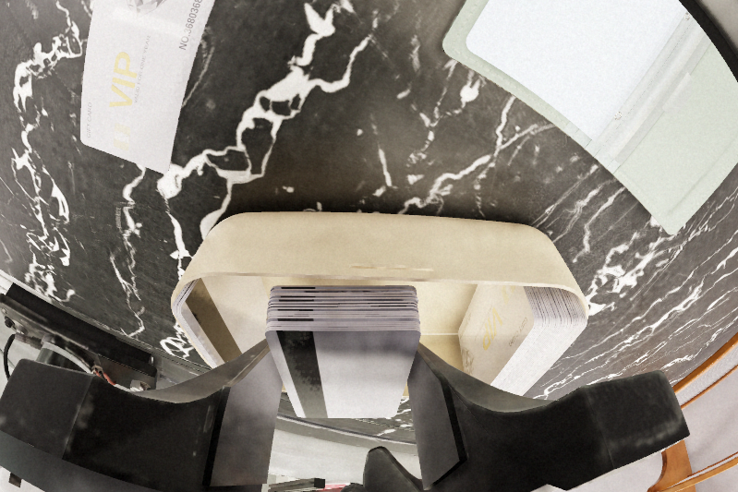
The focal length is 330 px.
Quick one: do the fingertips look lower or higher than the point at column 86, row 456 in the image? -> higher
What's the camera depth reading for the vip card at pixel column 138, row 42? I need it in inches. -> 3.2 inches
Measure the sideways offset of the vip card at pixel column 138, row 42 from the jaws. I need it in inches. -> 3.0 inches left
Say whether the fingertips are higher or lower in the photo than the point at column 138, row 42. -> lower
